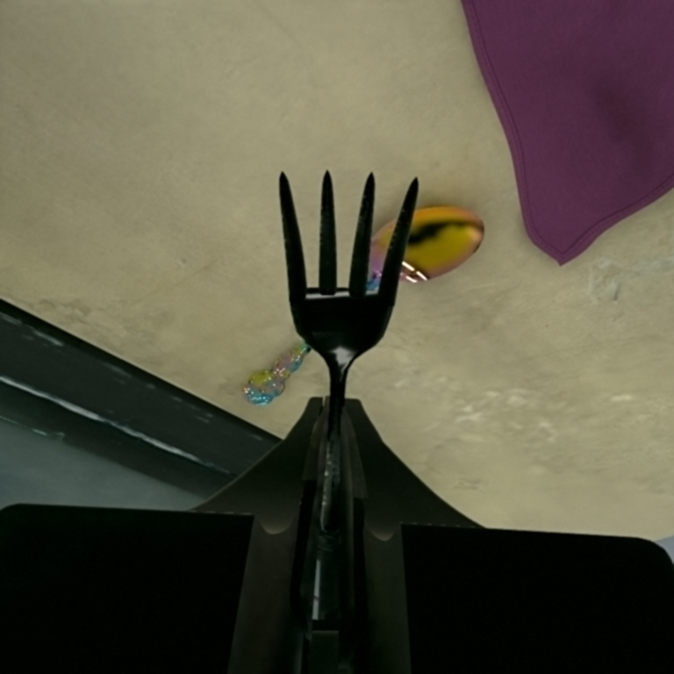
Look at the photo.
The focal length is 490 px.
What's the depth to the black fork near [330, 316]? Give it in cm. 11.6 centimetres
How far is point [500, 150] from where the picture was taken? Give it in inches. 8.4 inches
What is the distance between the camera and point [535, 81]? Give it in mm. 192 millimetres
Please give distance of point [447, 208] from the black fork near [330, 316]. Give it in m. 0.118 metres
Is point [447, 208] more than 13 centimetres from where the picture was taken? yep
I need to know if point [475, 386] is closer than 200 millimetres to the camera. nope
